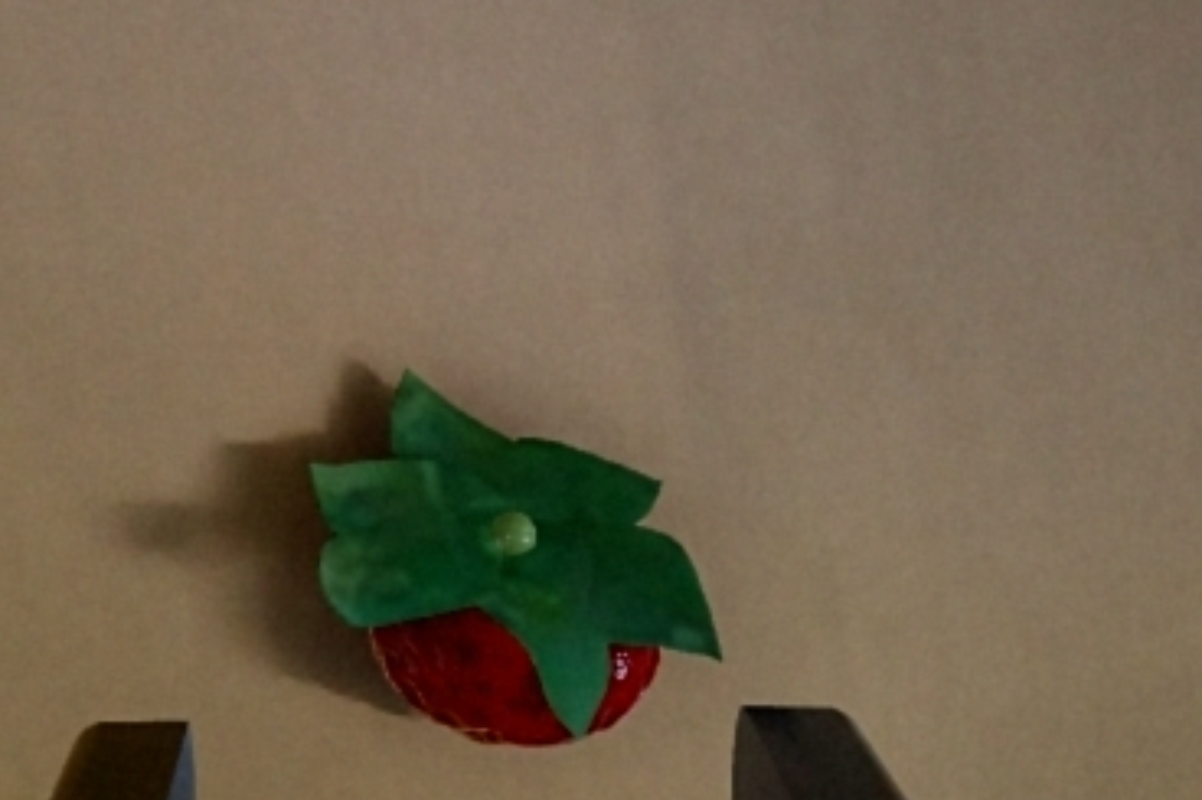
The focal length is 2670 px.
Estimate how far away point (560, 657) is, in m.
0.291
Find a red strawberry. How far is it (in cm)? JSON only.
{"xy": [530, 569], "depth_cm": 29.3}
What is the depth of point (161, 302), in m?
0.292
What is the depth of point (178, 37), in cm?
28.4
